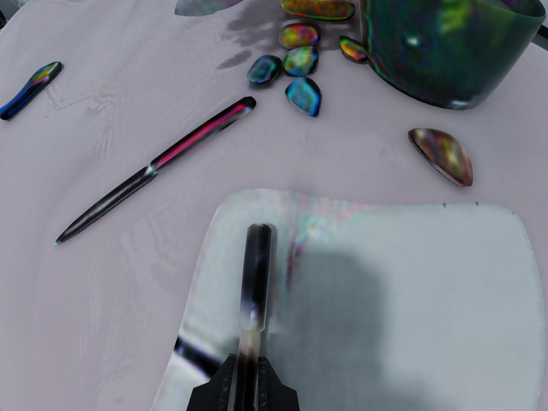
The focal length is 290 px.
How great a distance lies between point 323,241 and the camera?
6.61 inches

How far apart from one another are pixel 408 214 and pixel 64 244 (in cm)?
25.7

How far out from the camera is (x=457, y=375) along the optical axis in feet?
0.402

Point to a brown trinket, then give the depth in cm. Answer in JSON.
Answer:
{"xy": [446, 146], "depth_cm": 18.0}

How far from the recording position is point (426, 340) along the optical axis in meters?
0.135

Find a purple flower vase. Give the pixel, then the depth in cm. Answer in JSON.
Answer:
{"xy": [456, 48], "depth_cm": 14.4}

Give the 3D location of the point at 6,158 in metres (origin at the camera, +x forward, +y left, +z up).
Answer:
(0.231, 0.319, 0.050)

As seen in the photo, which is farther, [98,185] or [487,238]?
[98,185]

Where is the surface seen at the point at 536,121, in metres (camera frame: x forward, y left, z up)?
(0.192, -0.264, 0.077)

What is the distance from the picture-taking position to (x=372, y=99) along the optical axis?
214 mm

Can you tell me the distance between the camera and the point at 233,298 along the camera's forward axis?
0.158 meters

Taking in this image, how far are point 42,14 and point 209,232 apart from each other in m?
0.616

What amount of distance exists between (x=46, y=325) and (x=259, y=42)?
32.4cm

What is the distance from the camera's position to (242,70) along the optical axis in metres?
0.243

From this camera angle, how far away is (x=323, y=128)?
0.674ft

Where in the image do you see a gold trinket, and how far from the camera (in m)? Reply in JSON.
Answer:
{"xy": [307, 6], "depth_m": 0.248}

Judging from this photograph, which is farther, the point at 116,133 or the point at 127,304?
the point at 116,133

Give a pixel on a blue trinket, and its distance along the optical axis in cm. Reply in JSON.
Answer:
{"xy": [309, 92], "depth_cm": 21.3}

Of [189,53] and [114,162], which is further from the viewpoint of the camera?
[189,53]

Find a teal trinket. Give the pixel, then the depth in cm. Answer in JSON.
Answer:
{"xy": [266, 72], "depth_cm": 22.4}

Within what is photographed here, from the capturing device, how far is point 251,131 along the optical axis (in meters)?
0.211

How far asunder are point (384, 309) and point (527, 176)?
168 millimetres
